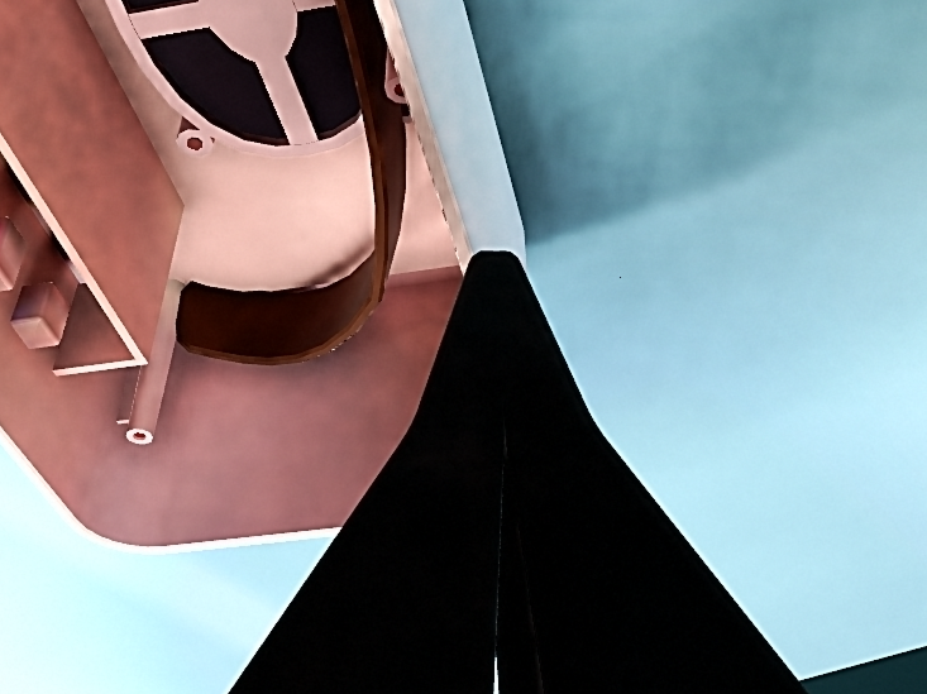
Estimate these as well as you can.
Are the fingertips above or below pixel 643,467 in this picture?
Above
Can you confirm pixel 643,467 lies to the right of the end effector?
Yes
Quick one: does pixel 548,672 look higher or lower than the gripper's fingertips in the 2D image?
Lower
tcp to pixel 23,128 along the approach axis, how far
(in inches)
About 2.0 in
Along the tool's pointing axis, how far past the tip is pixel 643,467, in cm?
About 8.6 cm
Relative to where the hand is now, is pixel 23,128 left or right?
Left
